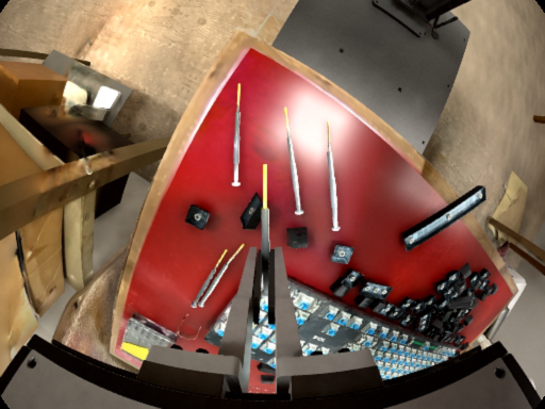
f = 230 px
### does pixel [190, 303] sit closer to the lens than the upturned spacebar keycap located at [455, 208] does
nope

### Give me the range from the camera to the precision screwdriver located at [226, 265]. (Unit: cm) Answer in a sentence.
The camera is separated from the precision screwdriver located at [226, 265] by 20.6 cm.

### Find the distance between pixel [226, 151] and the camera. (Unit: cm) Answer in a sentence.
Relative to the camera, pixel [226, 151] sits at a depth of 17.5 cm.

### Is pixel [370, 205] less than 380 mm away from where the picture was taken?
yep

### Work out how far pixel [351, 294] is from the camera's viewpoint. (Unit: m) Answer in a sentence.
The distance from the camera to pixel [351, 294] is 0.225 m.

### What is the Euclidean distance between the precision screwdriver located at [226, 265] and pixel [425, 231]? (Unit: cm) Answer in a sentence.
A straight line from the precision screwdriver located at [226, 265] to pixel [425, 231] would be 19.9 cm long.

